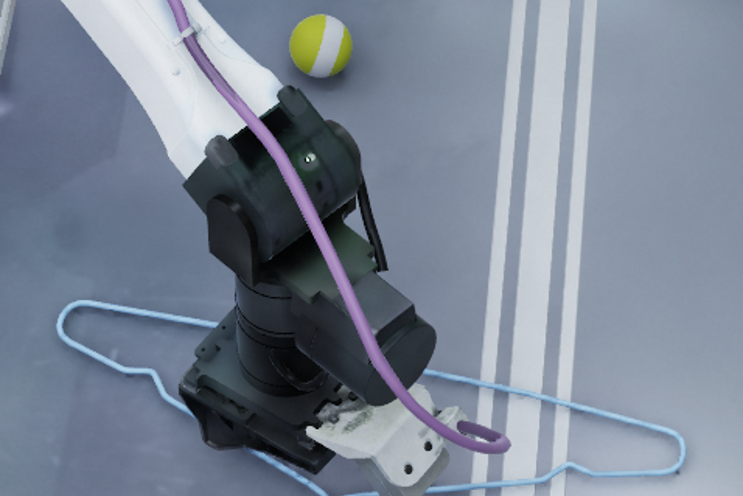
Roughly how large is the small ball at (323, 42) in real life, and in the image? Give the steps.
True size ≈ 4.2 cm
Edges: (298, 68), (343, 23)
Size in pixels = √((343 − 298)² + (68 − 23)²) = 64 px
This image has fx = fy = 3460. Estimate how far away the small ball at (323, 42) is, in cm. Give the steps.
Depth = focal length × true size / size in pixels = 3460 × 4.2 / 64 = 227.1 cm
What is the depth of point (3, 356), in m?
2.172
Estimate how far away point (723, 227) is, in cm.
226.6
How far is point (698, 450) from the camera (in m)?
2.156
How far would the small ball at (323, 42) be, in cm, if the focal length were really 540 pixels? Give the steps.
Depth = focal length × true size / size in pixels = 540 × 4.2 / 64 = 35.4 cm
